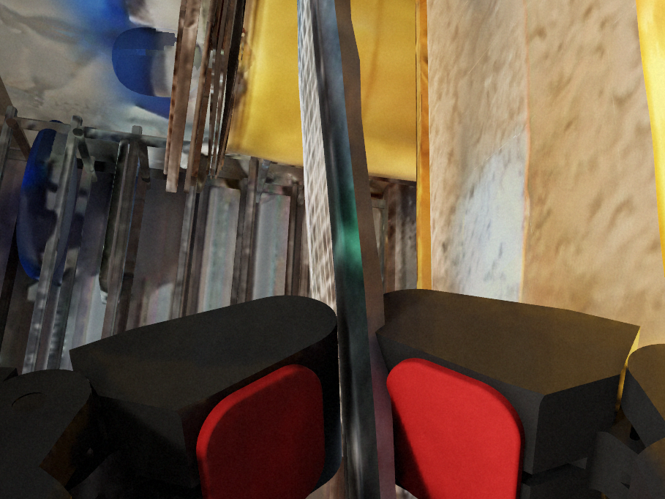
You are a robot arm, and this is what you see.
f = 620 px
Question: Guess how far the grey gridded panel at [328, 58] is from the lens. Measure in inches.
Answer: 5.8 inches

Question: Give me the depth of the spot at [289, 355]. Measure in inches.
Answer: 4.9 inches

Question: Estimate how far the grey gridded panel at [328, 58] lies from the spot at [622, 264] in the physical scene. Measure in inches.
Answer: 11.0 inches

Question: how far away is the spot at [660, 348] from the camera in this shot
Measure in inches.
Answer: 4.7 inches

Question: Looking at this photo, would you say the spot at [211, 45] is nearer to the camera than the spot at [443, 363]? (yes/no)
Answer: no

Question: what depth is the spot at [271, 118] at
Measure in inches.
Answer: 57.5 inches

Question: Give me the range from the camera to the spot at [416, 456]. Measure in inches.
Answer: 5.2 inches

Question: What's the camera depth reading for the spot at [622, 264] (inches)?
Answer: 14.4 inches

